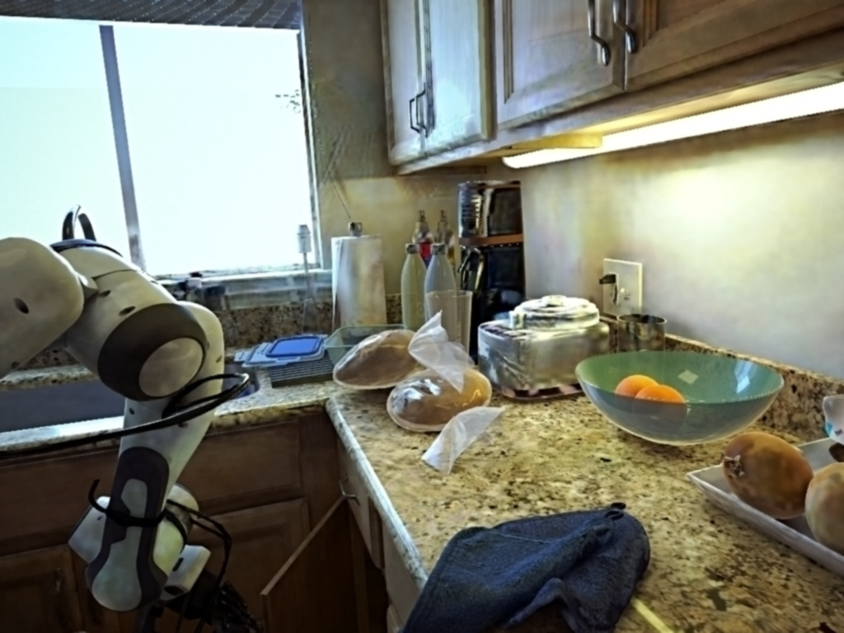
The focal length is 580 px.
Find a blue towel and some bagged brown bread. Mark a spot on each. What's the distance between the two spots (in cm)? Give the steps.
Blue towel: pixel (462, 591), depth ≈ 51.0 cm
Bagged brown bread: pixel (433, 395), depth ≈ 98.4 cm
Gap in the image plane ≈ 11.0 cm
Depth gap = 98.4 - 51.0 = 47.4 cm
Straight-line distance = sqrt(gap in the image plane^2 + depth gap^2) = sqrt(11.0^2 + 47.4^2) = 48.7 cm
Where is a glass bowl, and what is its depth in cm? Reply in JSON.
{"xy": [728, 398], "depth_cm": 94.2}
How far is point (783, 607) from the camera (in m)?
0.53
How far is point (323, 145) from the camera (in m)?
1.71
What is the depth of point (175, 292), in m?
1.63
